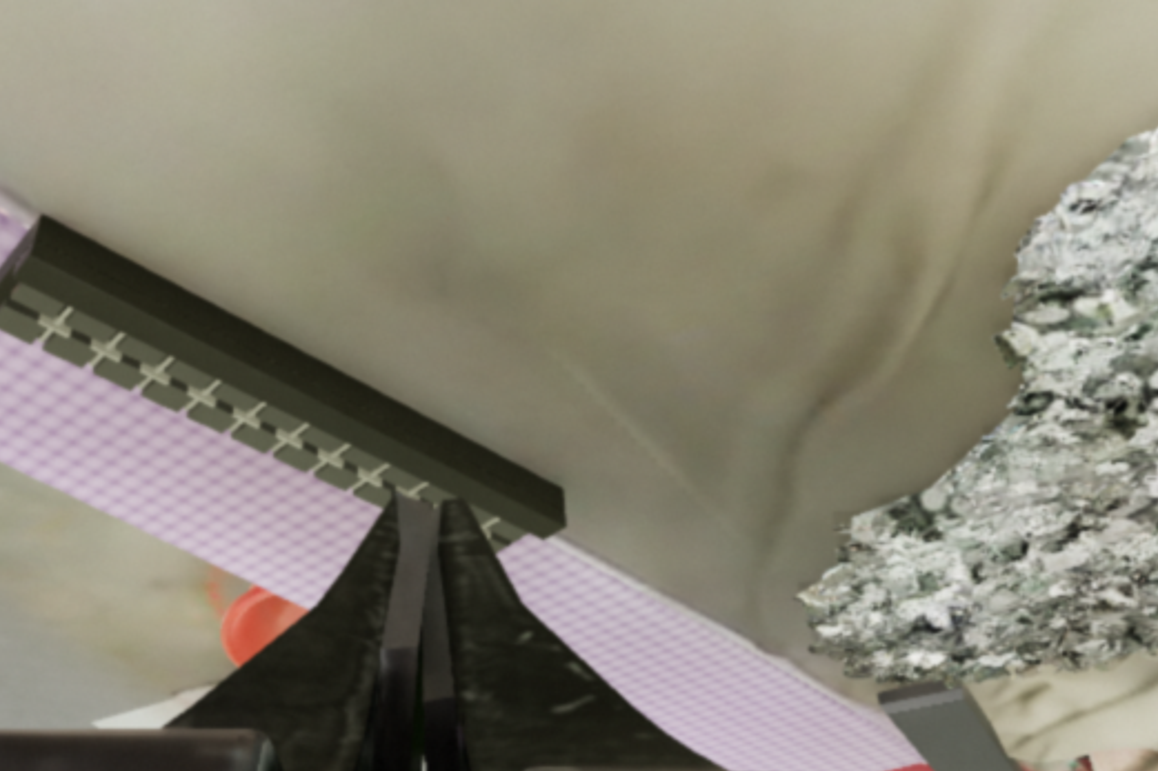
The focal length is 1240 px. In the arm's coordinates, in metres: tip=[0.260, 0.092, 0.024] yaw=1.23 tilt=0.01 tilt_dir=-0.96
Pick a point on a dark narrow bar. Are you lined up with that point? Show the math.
Dark narrow bar: pixel (141, 321)
Where the gripper would land: (431, 264)
Offset right in the image ≈ -0.038 m
Offset up in the image ≈ -0.004 m
Image right, in the arm's axes = (cos(yaw), sin(yaw)) = (cos(1.23), sin(1.23)) = (0.334, 0.942)
Image up, in the arm's axes = (-sin(yaw), cos(yaw)) = (-0.942, 0.334)
Move = offset right × image right + offset up × image up = -0.038 × (0.334, 0.942) + (-0.004) × (-0.942, 0.334) = (-0.009, -0.037) m
Goal = tip + move = (0.260, 0.092) + (-0.009, -0.037) = (0.251, 0.055) m
Length of the move = √((-0.009)² + (-0.037)²) = 0.038 m
Lined up (within 0.02 m)? 0.038 ≥ 0.02, so no
